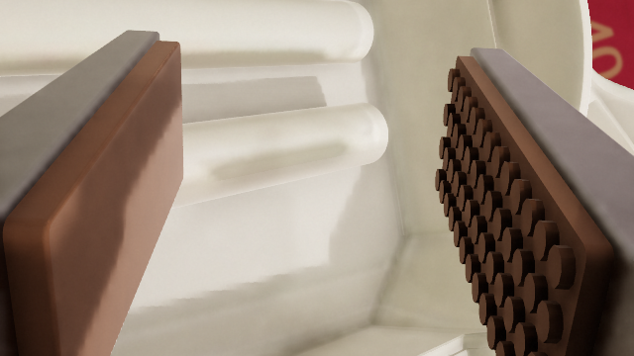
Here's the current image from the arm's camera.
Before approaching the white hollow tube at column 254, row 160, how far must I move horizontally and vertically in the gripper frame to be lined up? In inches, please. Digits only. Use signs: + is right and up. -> (-0.8, -2.4)
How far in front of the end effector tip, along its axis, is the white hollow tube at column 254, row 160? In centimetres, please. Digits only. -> 13.2
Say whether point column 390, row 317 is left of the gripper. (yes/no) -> no
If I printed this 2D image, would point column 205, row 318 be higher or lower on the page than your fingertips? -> lower
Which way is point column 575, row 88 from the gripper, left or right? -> right
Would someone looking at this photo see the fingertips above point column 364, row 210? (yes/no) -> yes
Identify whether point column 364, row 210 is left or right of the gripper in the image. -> right
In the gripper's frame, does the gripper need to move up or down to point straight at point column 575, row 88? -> down
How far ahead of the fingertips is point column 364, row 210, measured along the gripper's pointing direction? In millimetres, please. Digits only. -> 200
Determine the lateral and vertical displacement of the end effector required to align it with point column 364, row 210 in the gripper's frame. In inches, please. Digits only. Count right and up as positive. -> (0.8, -4.5)
